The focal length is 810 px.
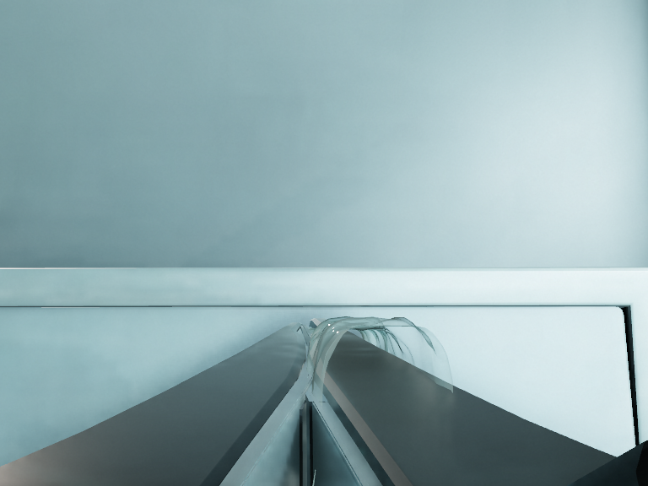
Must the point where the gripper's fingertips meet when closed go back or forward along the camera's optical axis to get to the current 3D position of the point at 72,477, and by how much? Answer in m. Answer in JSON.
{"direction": "back", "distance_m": 0.049}

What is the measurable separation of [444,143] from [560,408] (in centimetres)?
3.8

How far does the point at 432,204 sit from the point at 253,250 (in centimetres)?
2.4

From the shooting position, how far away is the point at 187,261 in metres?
0.106

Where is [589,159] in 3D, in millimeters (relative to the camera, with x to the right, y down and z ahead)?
(35, -11, 108)

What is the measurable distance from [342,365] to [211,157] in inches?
2.03

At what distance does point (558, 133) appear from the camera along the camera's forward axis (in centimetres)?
10.9

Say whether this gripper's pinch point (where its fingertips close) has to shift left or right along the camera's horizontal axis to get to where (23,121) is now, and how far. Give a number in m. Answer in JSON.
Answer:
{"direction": "left", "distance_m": 0.039}

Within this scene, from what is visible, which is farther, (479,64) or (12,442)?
(479,64)

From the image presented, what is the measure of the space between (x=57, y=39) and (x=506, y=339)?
71 mm

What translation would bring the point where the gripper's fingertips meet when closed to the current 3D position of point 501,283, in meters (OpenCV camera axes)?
(0.022, -0.010, 0.004)

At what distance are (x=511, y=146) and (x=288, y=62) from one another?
3.2 centimetres

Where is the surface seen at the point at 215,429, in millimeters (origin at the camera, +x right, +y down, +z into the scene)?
(-7, 11, 49)

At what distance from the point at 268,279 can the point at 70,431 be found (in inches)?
1.09

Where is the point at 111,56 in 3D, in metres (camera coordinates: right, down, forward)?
(-0.029, -0.025, 0.110)

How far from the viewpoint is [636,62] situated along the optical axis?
110 mm

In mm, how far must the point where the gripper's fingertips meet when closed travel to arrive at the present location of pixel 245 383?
30

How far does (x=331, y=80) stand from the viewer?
11.0 centimetres

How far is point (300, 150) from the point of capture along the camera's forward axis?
108 millimetres

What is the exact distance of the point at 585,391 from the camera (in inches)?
3.60

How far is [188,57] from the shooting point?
0.361ft

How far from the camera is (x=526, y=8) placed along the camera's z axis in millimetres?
111

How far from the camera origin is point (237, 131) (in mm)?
108
